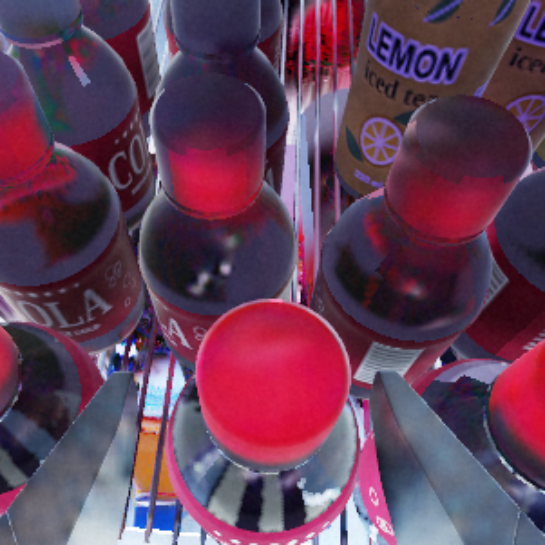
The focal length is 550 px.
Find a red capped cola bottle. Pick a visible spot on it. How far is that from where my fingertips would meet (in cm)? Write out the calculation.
Where the fingertips would meet: pixel (254, 388), depth ≈ 11.2 cm
Red capped cola bottle: pixel (281, 480), depth ≈ 11.6 cm
Ahead = object depth − fingertip depth = 11.6 − 11.2 = 0.4 cm
Right of the fingertips ≈ 0.6 cm
Down from the fingertips ≈ 2.1 cm
Total distance = √(ahead² + right² + down²) = √(0.4² + 0.6² + 2.1²) = 2.2 cm
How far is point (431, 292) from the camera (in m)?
0.145
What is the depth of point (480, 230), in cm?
13.1
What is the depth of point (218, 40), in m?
0.161
